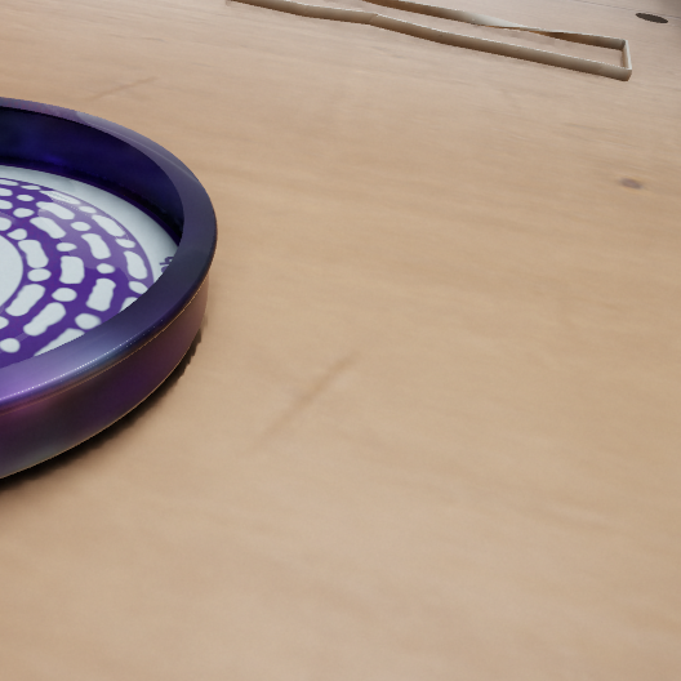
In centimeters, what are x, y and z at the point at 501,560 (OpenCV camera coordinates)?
(1.3, 1.8, 6.7)

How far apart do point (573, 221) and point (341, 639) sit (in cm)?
8.2

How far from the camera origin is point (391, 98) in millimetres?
152

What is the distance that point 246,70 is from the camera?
154 millimetres

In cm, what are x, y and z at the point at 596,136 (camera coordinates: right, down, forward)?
(4.9, -4.0, 15.1)

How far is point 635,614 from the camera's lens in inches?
2.58

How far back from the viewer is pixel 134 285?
8.8cm

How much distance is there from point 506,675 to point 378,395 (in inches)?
1.20

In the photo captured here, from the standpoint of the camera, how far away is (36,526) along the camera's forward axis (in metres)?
0.062

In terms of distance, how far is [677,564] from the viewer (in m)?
0.070

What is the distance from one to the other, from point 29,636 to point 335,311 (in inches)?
1.96

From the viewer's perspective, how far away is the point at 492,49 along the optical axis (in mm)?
184

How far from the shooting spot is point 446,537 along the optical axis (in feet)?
0.224

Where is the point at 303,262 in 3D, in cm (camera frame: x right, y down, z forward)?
(-0.5, -1.0, 10.0)

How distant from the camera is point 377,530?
0.068 metres
